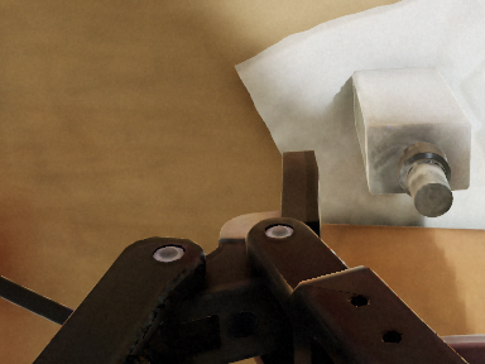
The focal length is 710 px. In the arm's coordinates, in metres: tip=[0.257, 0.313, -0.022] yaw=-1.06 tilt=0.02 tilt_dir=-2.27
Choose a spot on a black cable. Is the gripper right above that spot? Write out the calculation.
Black cable: pixel (23, 296)
Going straight down, the gripper lands at: (410, 132)
Error right in the image ≈ -0.125 m
Error up in the image ≈ -0.062 m
Image right, in the arm's axes = (cos(yaw), sin(yaw)) = (cos(-1.06), sin(-1.06)) = (0.489, -0.872)
Image up, in the arm's axes = (-sin(yaw), cos(yaw)) = (0.872, 0.489)
Move = error right × image right + error up × image up = -0.125 × (0.489, -0.872) + (-0.062) × (0.872, 0.489) = (-0.115, 0.079) m
Target = tip + move = (0.257, 0.313) + (-0.115, 0.079) = (0.142, 0.392) m
Distance to move = √((-0.115)² + 0.079²) = 0.140 m
Lined up (within 0.02 m)? 0.140 ≥ 0.02, so no
